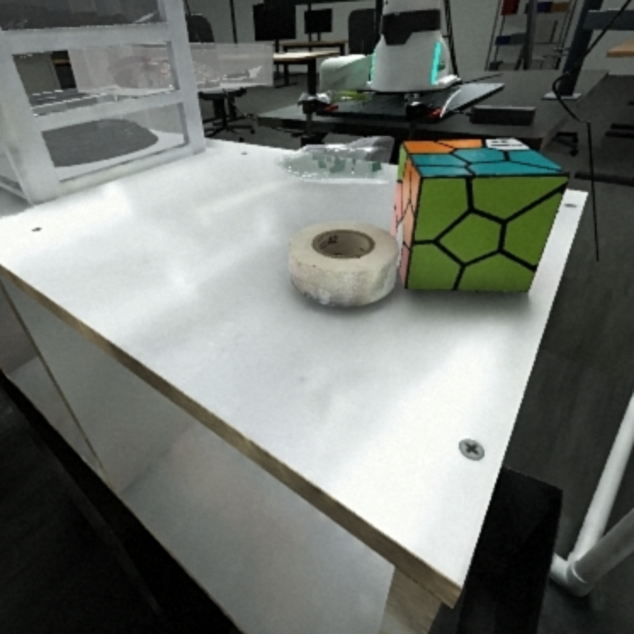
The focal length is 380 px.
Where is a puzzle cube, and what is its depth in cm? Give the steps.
Position in the image: (461, 223)
Edge pixels: (392, 212), (555, 217)
Span in pixels = √((555 - 392)² + (217 - 212)²) = 163 px
True span ≈ 7.5 cm
Depth = focal length × true span / span in pixels = 380 × 7.5 / 163 = 17.5 cm
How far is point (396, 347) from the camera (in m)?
0.157
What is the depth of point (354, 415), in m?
0.131
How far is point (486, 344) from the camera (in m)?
0.155
